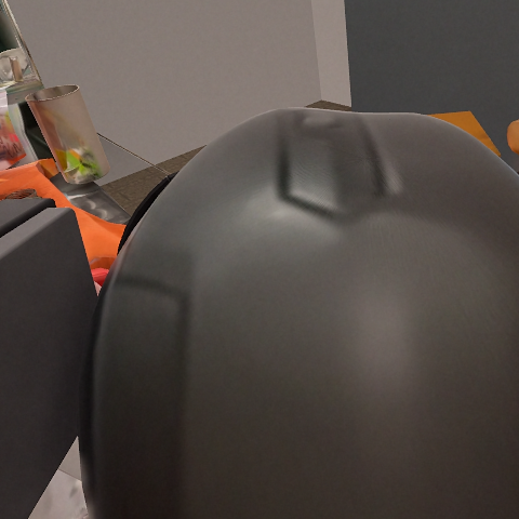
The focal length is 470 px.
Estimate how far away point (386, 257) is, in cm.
4.5
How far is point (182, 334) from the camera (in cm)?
4.3
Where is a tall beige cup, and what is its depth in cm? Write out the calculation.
Location: (72, 147)
Endpoints: (50, 87), (87, 182)
Apparent size = √((87 - 50)² + (182 - 87)²) = 102 px
True size ≈ 15.2 cm
Depth = focal length · true size / apparent size = 470 · 15.2 / 102 = 70.0 cm
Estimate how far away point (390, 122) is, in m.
0.074
